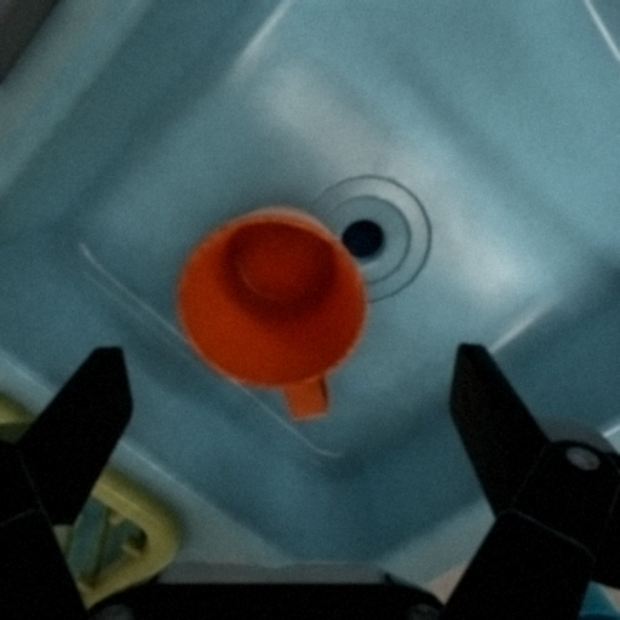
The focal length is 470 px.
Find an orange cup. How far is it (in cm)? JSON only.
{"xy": [237, 296], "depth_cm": 17.7}
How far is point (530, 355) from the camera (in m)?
0.186
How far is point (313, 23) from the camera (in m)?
0.145
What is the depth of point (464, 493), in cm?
17.0
